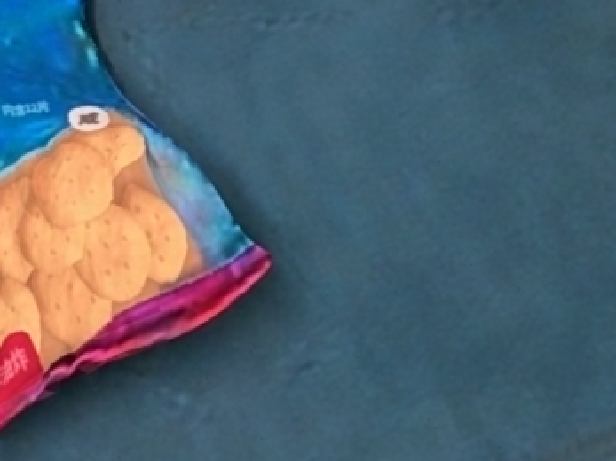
<question>Range to the point at (41, 398) in cm? No need to be exact.</question>
<answer>~82 cm</answer>
<question>Determine whether the point at (263, 100) is located at a distance greater than 40 cm from the camera. Return a boolean.</question>
<answer>true</answer>
<question>I want to know how far the point at (100, 151) is from the camera. Use cm. No need to be exact.</question>
<answer>~83 cm</answer>
<question>How far is the point at (116, 357) from me, looking through this camera in cm? No need to be exact.</question>
<answer>~82 cm</answer>
<question>What is the direct line distance between the point at (41, 398) and the point at (100, 151) in cm? No need to be exact.</question>
<answer>~8 cm</answer>
<question>The point at (165, 105) is how far from the point at (554, 242) in cm? No need to be exact.</question>
<answer>~15 cm</answer>
<question>What's the distance to the point at (554, 242) from the camera position in cm? No need to be exact.</question>
<answer>~84 cm</answer>
<question>what is distance of the point at (192, 355) to the camera
Use cm. No need to be exact.</question>
<answer>~85 cm</answer>
